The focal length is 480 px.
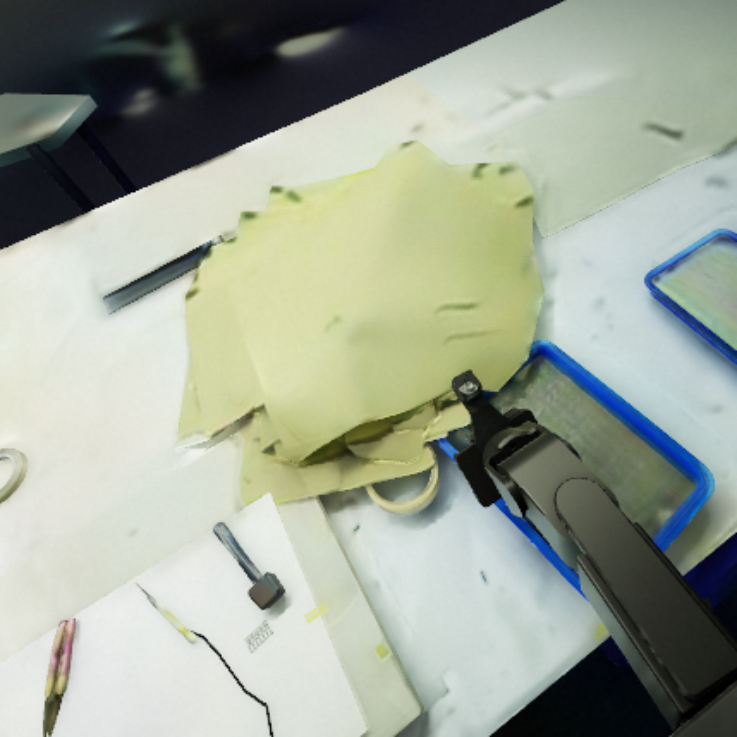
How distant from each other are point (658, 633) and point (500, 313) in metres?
0.444

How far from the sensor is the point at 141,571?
0.660 metres

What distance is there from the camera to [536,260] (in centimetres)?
74.7

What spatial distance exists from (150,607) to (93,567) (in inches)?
3.97

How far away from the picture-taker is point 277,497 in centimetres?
66.1

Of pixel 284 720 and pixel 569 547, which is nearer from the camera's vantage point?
pixel 569 547

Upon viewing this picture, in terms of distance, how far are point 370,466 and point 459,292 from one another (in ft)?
0.910

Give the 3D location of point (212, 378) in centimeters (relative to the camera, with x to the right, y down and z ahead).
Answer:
(-23.4, 0.4, 77.6)

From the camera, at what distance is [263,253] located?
85.9cm

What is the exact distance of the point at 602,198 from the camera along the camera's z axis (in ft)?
2.638

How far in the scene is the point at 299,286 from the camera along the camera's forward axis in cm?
76.2

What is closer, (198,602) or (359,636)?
(359,636)

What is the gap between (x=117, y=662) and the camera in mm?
618

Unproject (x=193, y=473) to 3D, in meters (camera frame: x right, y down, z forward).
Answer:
(-0.231, 0.130, 0.706)

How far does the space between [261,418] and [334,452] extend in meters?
0.111

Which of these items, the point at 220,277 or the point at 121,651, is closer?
the point at 121,651

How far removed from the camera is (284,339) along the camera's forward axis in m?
0.715
